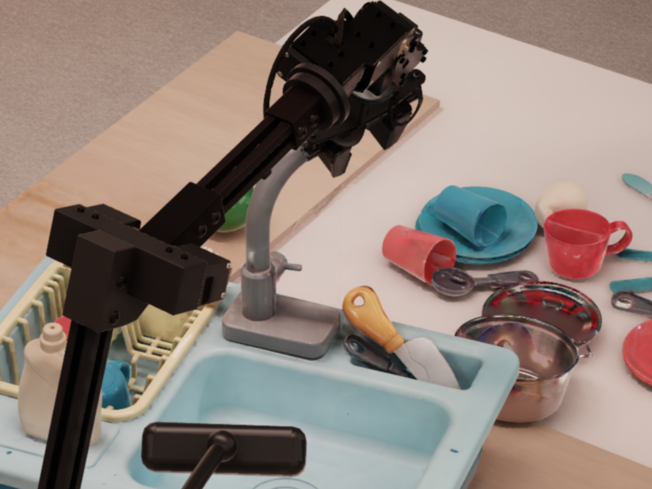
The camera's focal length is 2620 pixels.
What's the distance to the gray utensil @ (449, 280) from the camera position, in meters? Approximately 2.25 metres.
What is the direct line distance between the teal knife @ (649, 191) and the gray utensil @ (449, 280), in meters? Approximately 0.23 metres.
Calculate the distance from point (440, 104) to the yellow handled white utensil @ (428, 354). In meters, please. Approximately 0.55 metres.
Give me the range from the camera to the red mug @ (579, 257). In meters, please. Approximately 2.24 metres.
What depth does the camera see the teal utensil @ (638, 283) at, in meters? Approximately 2.25 metres.
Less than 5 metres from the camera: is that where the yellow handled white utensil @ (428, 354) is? Yep.
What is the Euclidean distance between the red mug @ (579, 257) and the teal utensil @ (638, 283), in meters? Approximately 0.06 metres.
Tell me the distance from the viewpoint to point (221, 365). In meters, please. Approximately 1.99 metres.
